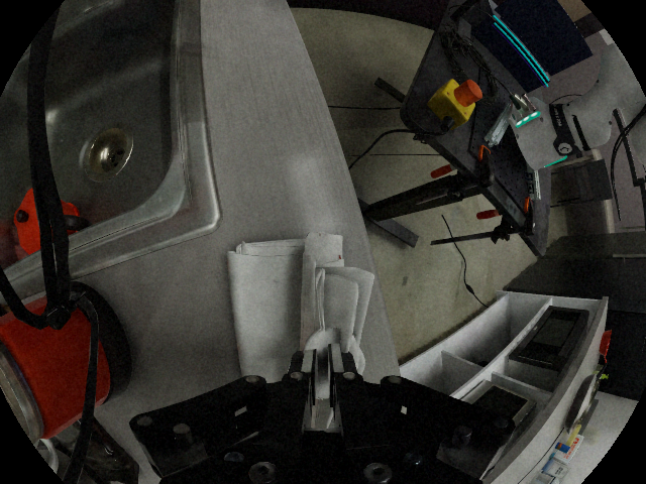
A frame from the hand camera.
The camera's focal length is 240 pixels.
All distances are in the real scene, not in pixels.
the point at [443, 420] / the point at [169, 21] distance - 55.1 cm.
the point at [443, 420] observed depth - 6.0 cm.
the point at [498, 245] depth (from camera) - 156.1 cm.
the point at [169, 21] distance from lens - 22.8 cm.
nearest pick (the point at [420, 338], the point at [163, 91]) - The point at [163, 91].
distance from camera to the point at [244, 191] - 18.7 cm.
